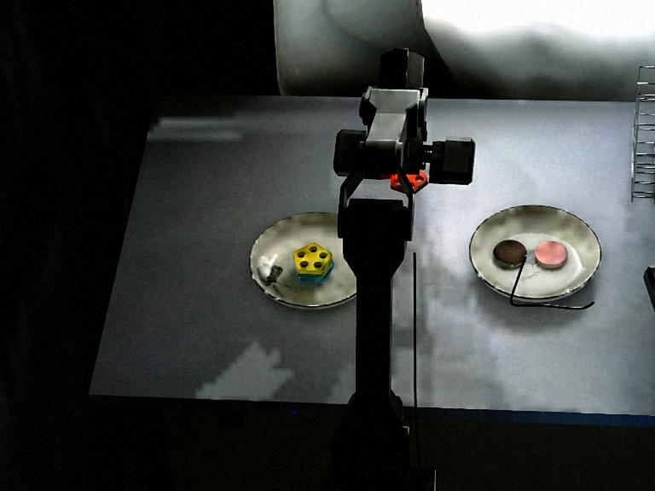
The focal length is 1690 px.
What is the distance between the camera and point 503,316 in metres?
2.249

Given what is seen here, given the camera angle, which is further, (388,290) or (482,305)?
(482,305)

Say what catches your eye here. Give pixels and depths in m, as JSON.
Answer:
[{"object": "wire dish rack", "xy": [634, 135], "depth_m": 2.400}, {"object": "brown round disc", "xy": [511, 248], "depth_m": 2.314}, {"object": "pink round disc", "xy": [546, 252], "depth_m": 2.307}, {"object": "yellow pentagon block", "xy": [315, 258], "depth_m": 2.298}]

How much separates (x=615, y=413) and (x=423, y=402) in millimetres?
242

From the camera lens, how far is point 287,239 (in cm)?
235.3

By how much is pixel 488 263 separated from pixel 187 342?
1.388 feet

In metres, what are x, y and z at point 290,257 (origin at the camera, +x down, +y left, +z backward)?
(0.017, 0.051, -2.335)

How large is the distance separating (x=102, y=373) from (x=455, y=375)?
1.515 ft

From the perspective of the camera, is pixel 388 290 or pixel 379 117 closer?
pixel 388 290

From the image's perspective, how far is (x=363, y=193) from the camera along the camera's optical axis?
95.49 inches

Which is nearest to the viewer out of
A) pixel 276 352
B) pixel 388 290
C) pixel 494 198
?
pixel 388 290

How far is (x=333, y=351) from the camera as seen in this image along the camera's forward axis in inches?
87.52

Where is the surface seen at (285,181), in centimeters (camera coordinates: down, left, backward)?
(-9.2, 6.1, -245.1)

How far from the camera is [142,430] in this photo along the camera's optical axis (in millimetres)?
2289

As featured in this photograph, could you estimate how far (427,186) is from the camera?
242.9 cm

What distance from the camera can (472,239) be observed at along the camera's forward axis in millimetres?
2307

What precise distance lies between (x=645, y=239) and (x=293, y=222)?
488 mm

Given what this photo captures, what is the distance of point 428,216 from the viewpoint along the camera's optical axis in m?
2.387
